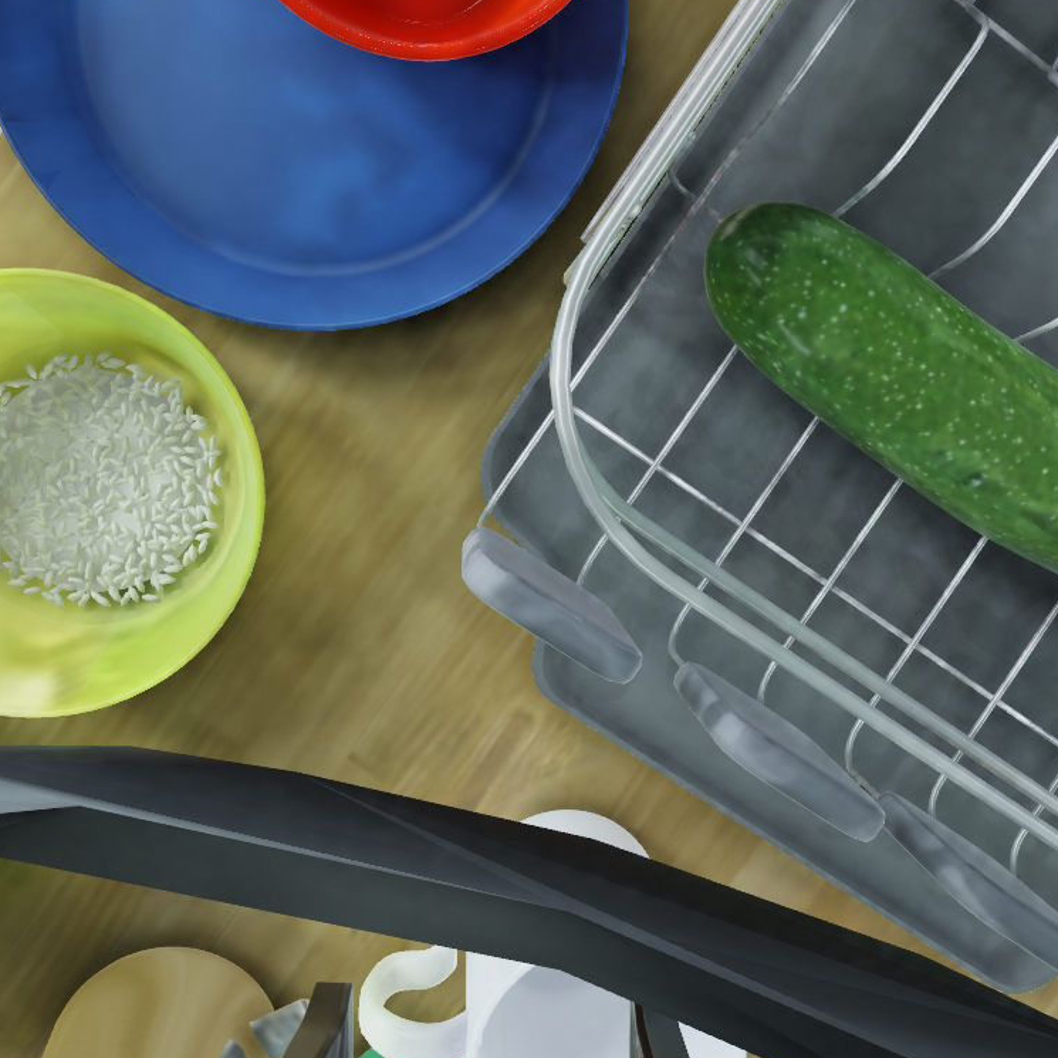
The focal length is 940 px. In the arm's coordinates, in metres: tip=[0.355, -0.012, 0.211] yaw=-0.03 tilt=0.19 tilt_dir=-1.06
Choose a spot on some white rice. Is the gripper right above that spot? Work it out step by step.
White rice: pixel (63, 493)
Where the gripper would land: (463, 757)
Gap right in the image ≈ -0.123 m
Gap up in the image ≈ 0.090 m
Image right, in the arm's axes = (cos(yaw), sin(yaw)) = (cos(-0.03), sin(-0.03)) = (1.000, -0.030)
Image up, in the arm's axes = (-sin(yaw), cos(yaw)) = (0.030, 1.000)
Move = gap right × image right + gap up × image up = -0.123 × (1.000, -0.030) + 0.090 × (0.030, 1.000) = (-0.120, 0.094) m
New position = tip + move = (0.355, -0.012) + (-0.120, 0.094) = (0.235, 0.082) m
Length of the move = √((-0.120)² + 0.094²) = 0.152 m
Lined up (within 0.02 m)? 0.152 ≥ 0.02, so no
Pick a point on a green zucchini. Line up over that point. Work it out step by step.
Green zucchini: pixel (807, 307)
Where the gripper would land: (463, 757)
Gap right in the image ≈ 0.078 m
Gap up in the image ≈ 0.141 m
Image right, in the arm's axes = (cos(yaw), sin(yaw)) = (cos(-0.03), sin(-0.03)) = (1.000, -0.030)
Image up, in the arm's axes = (-sin(yaw), cos(yaw)) = (0.030, 1.000)
Move = gap right × image right + gap up × image up = 0.078 × (1.000, -0.030) + 0.141 × (0.030, 1.000) = (0.082, 0.139) m
New position = tip + move = (0.355, -0.012) + (0.082, 0.139) = (0.437, 0.127) m
Length of the move = √(0.082² + 0.139²) = 0.161 m
Lined up to begin with (within 0.02 m)? 0.161 ≥ 0.02, so no
